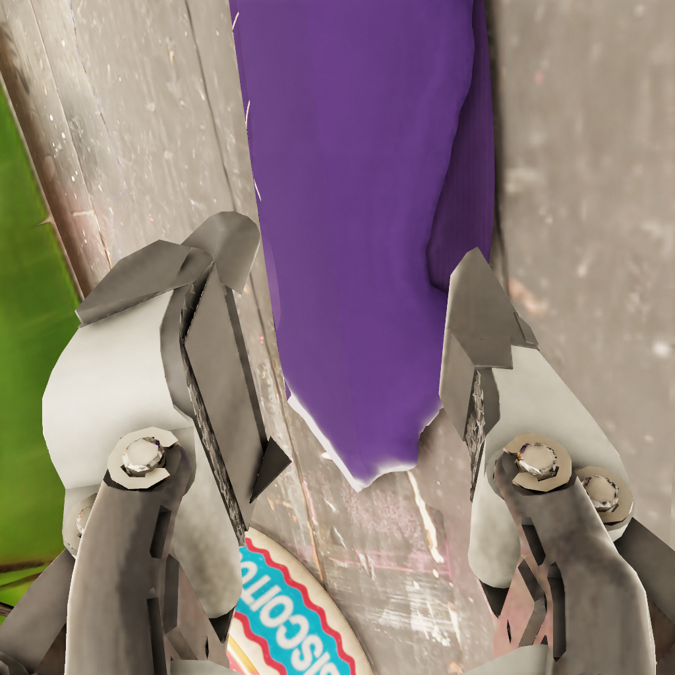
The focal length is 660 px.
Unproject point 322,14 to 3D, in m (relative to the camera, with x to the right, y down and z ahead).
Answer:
(-0.004, -0.080, 0.161)

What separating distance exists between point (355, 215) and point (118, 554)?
12.4 cm

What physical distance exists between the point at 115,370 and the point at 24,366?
0.797ft

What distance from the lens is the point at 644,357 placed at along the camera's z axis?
0.154 metres

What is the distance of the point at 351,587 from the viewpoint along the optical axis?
0.271 metres

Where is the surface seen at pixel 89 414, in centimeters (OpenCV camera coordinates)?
(-3.3, 1.0, 8.7)

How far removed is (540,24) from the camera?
0.470ft

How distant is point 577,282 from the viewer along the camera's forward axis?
0.158m

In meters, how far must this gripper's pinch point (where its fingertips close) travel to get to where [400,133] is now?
0.049

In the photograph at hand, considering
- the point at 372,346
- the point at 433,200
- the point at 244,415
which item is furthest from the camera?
the point at 372,346

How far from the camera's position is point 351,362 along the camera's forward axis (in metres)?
0.201

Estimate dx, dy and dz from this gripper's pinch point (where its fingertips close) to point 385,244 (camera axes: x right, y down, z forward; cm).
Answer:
(1.0, -1.5, 4.2)

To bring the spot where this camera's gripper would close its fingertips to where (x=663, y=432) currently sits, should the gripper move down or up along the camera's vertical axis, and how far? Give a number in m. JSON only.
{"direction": "down", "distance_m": 0.033}

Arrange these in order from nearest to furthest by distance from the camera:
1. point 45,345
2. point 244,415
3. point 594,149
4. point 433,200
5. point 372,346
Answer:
point 244,415, point 594,149, point 433,200, point 372,346, point 45,345

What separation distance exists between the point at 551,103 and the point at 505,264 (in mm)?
41

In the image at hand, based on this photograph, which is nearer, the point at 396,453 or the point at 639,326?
the point at 639,326

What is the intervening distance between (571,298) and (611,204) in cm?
2.5

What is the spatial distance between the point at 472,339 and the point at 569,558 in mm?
46

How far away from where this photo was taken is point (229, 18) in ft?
0.673

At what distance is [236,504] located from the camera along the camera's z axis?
122mm

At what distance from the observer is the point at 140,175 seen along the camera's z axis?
0.270 m

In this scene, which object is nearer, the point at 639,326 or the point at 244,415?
the point at 244,415

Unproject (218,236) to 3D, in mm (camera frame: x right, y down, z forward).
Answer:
(-18, -15, 97)

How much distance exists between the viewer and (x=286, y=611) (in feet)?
0.890

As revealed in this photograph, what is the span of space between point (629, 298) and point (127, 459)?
120 mm

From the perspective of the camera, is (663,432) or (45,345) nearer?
(663,432)

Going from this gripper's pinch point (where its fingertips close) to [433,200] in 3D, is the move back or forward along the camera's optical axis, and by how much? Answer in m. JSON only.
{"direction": "forward", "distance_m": 0.031}
